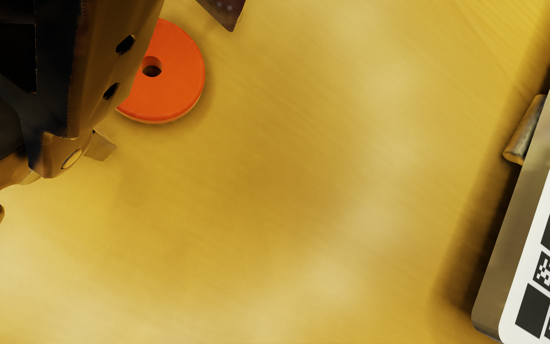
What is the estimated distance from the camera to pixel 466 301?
0.164 m

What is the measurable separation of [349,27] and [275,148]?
0.069m

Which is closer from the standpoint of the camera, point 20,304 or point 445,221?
point 20,304

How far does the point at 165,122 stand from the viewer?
0.120 meters

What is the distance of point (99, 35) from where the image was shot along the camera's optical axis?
0.096 ft

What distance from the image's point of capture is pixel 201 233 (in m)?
0.125

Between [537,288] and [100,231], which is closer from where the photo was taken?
[100,231]

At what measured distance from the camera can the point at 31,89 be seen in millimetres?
39

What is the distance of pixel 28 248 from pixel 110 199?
29mm

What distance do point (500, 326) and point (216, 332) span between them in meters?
0.124

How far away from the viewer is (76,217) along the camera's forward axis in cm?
11.2

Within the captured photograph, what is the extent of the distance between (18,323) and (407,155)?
169 mm

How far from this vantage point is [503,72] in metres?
0.181

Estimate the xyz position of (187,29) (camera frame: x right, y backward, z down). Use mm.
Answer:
(-35, -127, -57)

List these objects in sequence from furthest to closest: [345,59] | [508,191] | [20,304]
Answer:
[508,191], [345,59], [20,304]

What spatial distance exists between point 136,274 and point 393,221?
114 mm

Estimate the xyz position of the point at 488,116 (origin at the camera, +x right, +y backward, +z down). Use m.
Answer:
(0.117, -0.176, -0.031)

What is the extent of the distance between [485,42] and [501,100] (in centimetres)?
3.3

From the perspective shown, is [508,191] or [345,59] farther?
[508,191]

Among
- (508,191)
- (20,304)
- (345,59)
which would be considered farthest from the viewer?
(508,191)

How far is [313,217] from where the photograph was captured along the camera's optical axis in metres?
0.140

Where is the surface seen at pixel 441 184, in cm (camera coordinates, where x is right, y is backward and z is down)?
(8.4, -16.3, 0.6)

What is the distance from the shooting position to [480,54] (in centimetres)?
17.6
